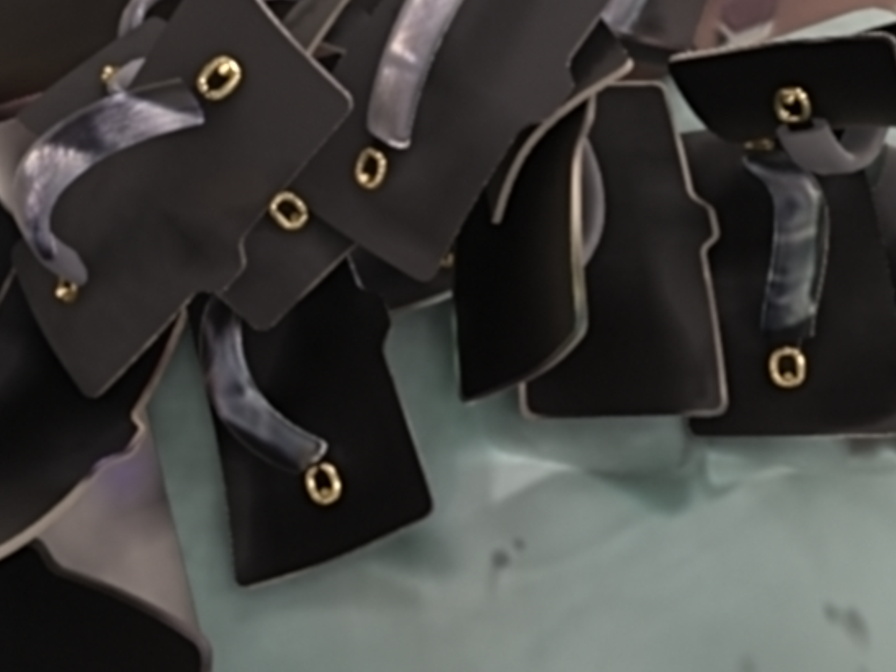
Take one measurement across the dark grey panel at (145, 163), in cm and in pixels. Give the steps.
Physical span ≈ 10.9 cm
Endpoints: (86, 108), (243, 255)
Span in pixels = √((243 - 86)² + (255 - 108)²) = 215 px
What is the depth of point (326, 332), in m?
0.470
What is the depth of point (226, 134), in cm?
40.1
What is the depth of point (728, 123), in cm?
47.2
